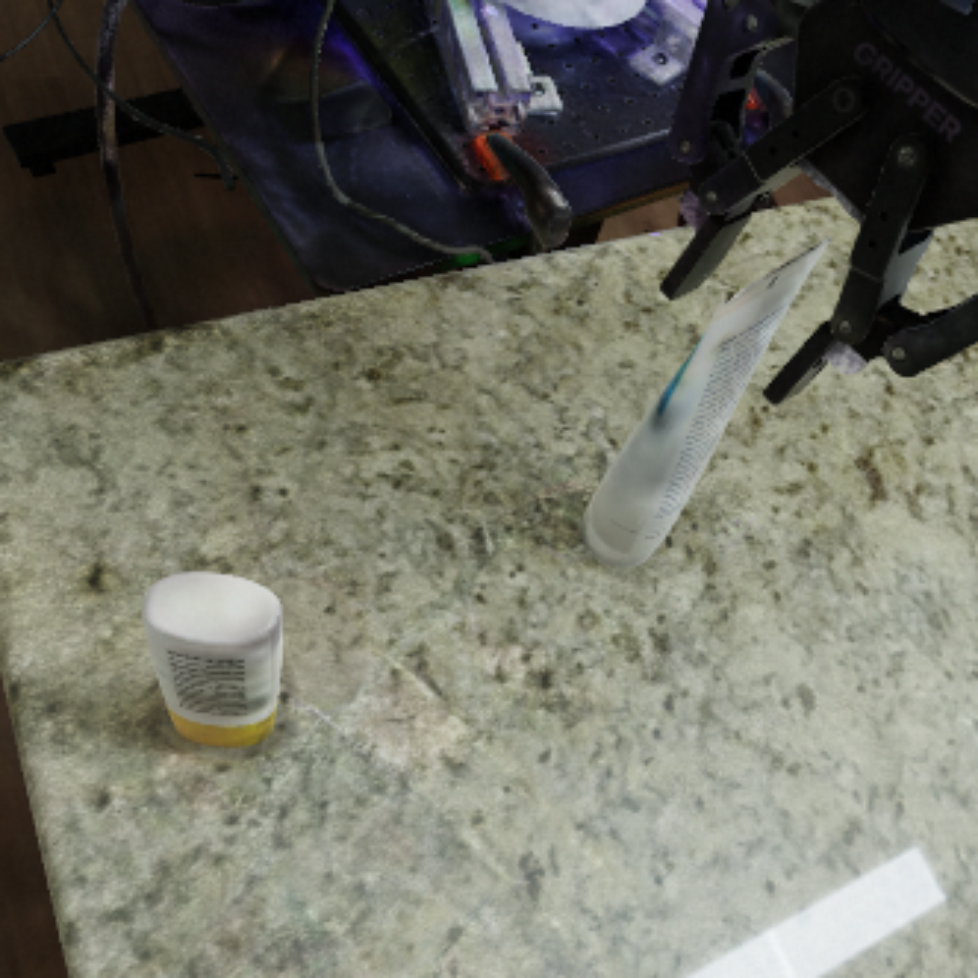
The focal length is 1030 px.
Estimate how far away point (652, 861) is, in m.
0.419
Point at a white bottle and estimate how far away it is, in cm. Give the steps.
Position in the image: (195, 623)
Edges: (150, 649), (282, 649)
Size in the image = 282 − 150 = 132 px
True size ≈ 3.9 cm
Depth = focal length × true size ÷ size in the image = 1030 × 3.9 ÷ 132 = 30.4 cm
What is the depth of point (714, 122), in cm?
34.9
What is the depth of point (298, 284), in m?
1.570
